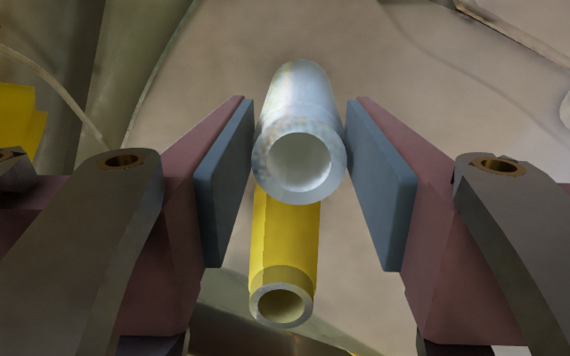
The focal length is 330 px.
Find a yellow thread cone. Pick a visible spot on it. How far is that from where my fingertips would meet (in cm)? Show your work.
Where the fingertips would meet: pixel (299, 128), depth ≈ 10.9 cm
Yellow thread cone: pixel (281, 247), depth ≈ 17.5 cm
Forward = object depth - fingertip depth = 17.5 - 10.9 = 6.6 cm
Right of the fingertips ≈ -0.7 cm
Down from the fingertips ≈ 5.3 cm
Total distance = √(forward² + right² + down²) = √(6.6² + (-0.7)² + 5.3²) = 8.5 cm
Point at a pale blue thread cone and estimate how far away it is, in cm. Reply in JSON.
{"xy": [313, 127], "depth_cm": 8.8}
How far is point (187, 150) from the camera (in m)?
0.060
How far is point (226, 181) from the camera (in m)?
0.065
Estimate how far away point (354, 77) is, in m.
0.226
